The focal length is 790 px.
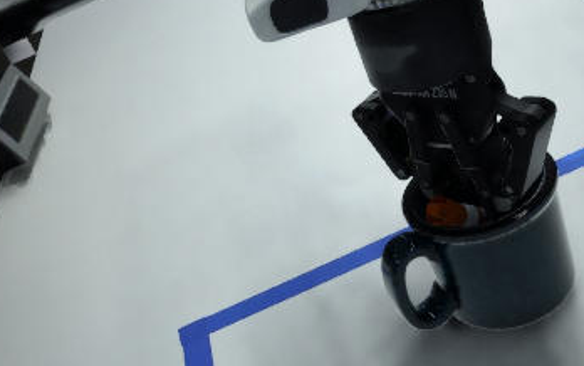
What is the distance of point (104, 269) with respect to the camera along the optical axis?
80.7cm

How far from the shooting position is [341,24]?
109.4 cm

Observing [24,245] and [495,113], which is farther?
[24,245]

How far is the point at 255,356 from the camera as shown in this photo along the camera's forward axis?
0.610 m

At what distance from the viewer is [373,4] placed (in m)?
0.409

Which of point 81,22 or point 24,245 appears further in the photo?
point 81,22

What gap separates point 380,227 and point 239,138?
11.71 inches

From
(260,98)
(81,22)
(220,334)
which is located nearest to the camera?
(220,334)

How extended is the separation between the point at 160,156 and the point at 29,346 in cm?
30.4

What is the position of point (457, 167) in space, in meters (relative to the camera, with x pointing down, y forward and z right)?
(-0.011, 0.561, 0.118)

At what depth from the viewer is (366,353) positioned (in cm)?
56.6

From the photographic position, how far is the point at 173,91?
3.717 ft

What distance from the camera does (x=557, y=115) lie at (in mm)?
715

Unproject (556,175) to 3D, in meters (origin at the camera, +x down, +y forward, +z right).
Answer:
(-0.005, 0.496, 0.167)

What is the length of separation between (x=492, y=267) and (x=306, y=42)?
650mm

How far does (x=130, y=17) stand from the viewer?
1534 mm

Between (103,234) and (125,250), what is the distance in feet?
0.197
